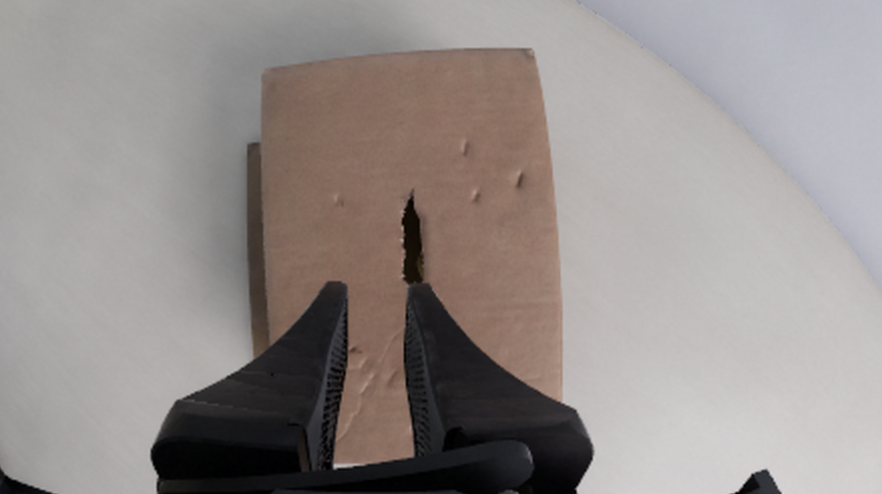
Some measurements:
How distant is the spot at (183, 348) from the gripper fingertips, in cm?
=> 24.6
Should the jaws be shifted right to match up with the spot at (29, 191)? (yes/no)
=> no
What's the camera depth reading for the spot at (29, 191), in cm?
=> 33.4
